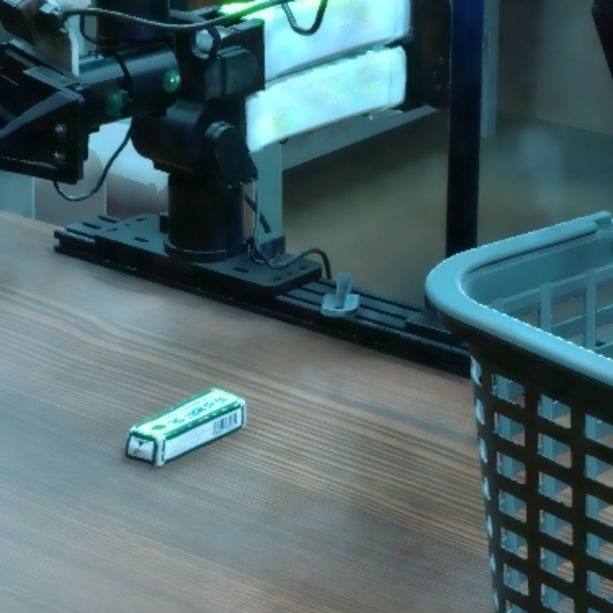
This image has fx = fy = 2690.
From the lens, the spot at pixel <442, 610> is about 1.68 m away.
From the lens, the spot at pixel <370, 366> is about 2.05 m away.
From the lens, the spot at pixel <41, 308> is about 2.17 m away.
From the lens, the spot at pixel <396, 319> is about 2.09 m away.
